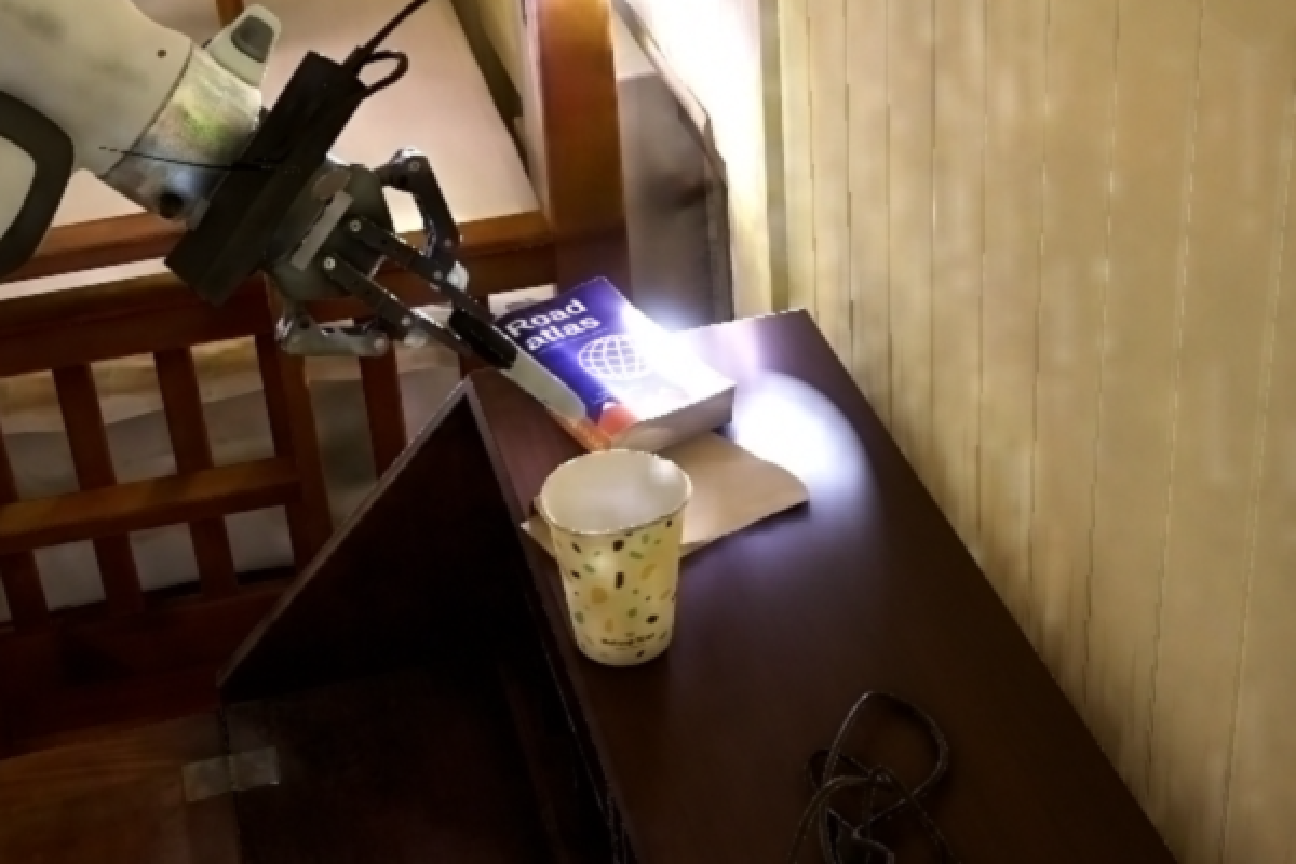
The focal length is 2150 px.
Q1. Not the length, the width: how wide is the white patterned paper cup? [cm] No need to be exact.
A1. 8

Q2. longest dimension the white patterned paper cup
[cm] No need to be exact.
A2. 13

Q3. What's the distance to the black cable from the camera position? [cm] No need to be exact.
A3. 116

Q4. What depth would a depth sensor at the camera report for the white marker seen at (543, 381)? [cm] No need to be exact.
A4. 126

